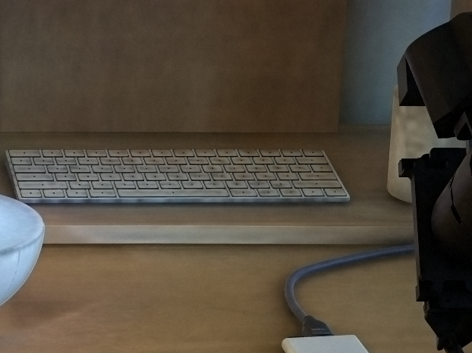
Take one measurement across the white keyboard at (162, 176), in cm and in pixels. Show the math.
True size ≈ 27.5 cm
Edges: (9, 176), (338, 176)
Size in pixels = 338 − 9 = 329 px
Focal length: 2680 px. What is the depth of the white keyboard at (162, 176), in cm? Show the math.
Distance = focal length × true size ÷ size in pixels = 2680 × 27.5 ÷ 329 = 224.0 cm
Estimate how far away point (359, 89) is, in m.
2.426
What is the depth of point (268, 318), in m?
2.007
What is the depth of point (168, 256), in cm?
212.1
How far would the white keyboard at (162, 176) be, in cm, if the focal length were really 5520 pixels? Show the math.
Distance = focal length × true size ÷ size in pixels = 5520 × 27.5 ÷ 329 = 461.4 cm
